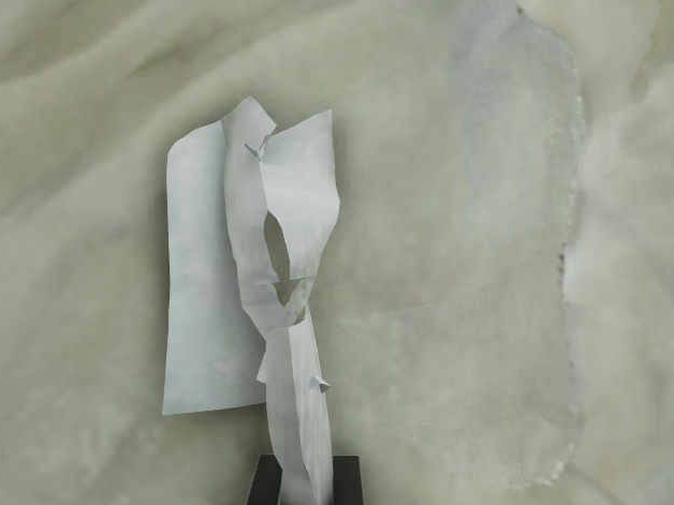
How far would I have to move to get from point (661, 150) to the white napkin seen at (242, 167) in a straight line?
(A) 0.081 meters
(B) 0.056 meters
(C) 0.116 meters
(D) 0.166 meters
C
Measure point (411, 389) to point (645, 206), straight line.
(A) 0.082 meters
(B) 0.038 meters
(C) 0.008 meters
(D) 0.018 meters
A
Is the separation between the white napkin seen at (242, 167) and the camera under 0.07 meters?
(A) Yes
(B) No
B
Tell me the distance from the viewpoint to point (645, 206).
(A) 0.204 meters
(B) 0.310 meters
A
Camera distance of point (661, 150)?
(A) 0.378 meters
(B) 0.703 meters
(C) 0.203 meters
C
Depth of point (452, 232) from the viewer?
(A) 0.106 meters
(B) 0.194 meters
B
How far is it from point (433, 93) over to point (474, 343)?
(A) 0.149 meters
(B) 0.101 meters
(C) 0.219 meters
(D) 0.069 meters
D
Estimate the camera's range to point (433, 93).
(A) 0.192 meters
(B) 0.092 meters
A
